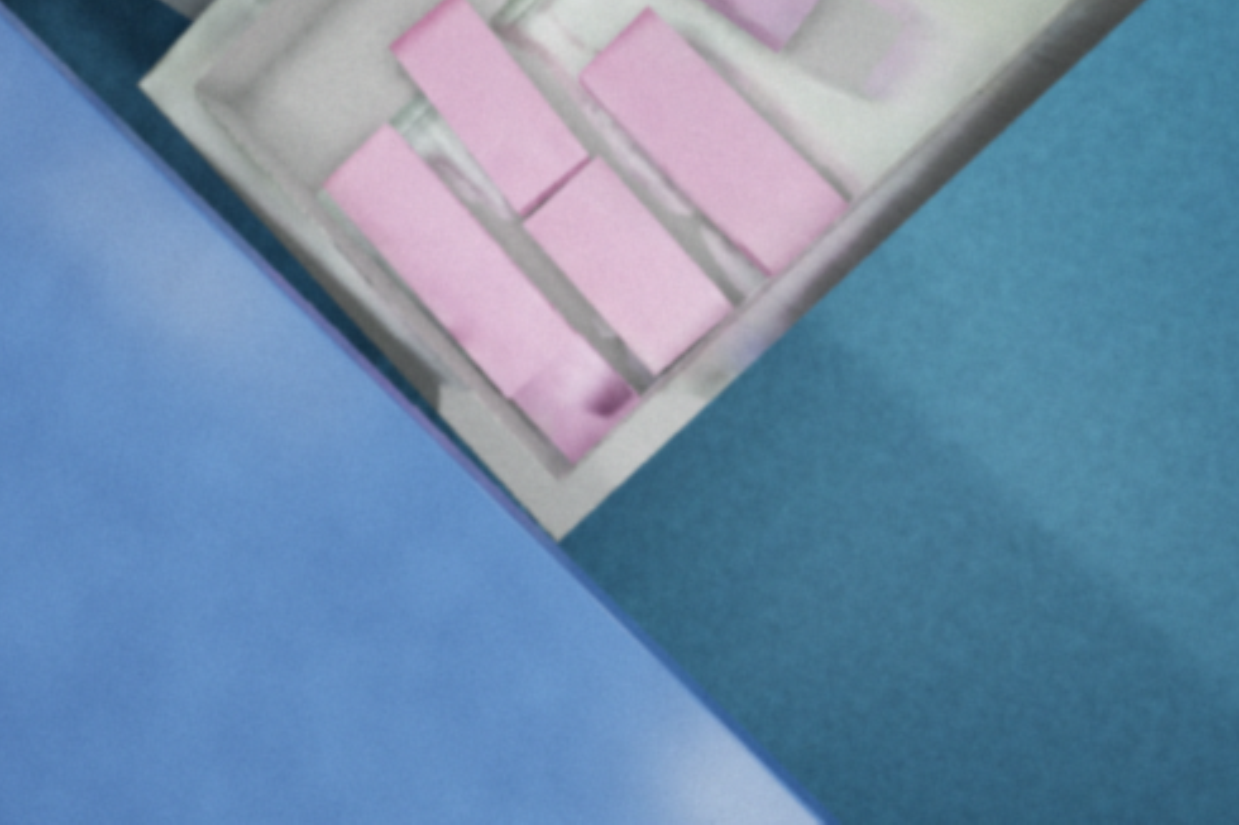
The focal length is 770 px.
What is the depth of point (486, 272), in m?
0.500
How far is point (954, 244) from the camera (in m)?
1.062
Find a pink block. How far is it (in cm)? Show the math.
Pixel: (666, 125)
Edge pixels: (672, 180), (748, 105)
Span in the image = √((748 − 672)² + (180 − 105)²) = 107 px
True span ≈ 6.6 cm
Depth = focal length × true span ÷ span in the image = 770 × 6.6 ÷ 107 = 47.5 cm
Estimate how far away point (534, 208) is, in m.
0.521
